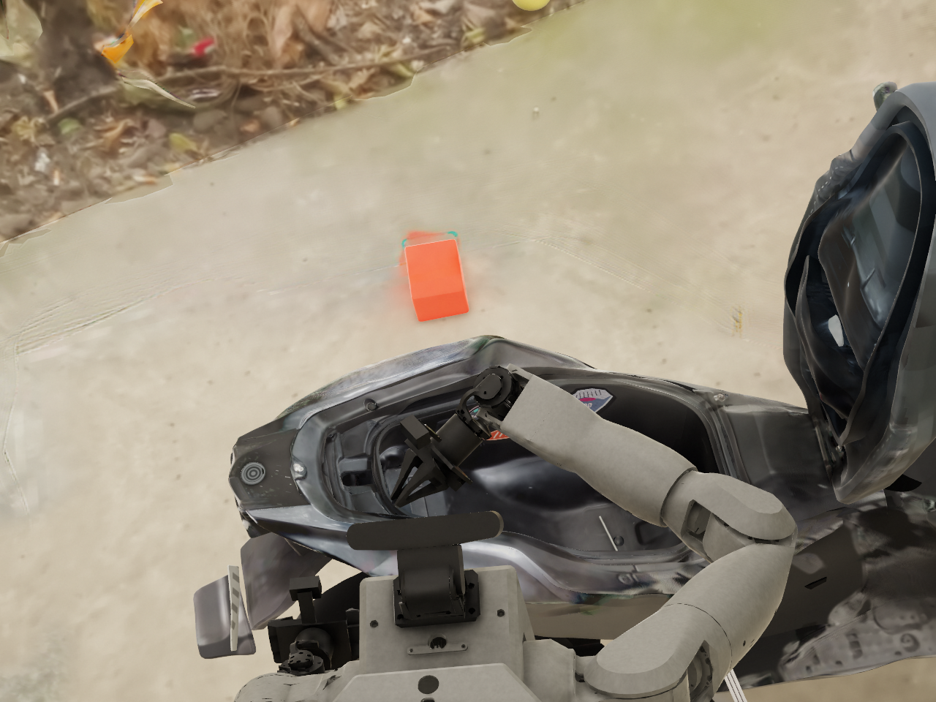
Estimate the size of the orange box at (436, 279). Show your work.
Actual size ≈ 16.5 cm
Opposite edges: (430, 242), (442, 317)
Size in pixels = √((442 - 430)² + (317 - 242)²) = 76 px
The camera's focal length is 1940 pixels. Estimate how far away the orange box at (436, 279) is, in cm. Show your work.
Depth = focal length × actual size / size in pixels = 1940 × 16.5 / 76 = 421.2 cm
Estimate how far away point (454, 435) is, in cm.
279.3
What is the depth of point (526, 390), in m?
2.77
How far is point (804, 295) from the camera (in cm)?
281.7
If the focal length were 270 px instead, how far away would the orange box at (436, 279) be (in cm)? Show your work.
Depth = focal length × actual size / size in pixels = 270 × 16.5 / 76 = 58.6 cm
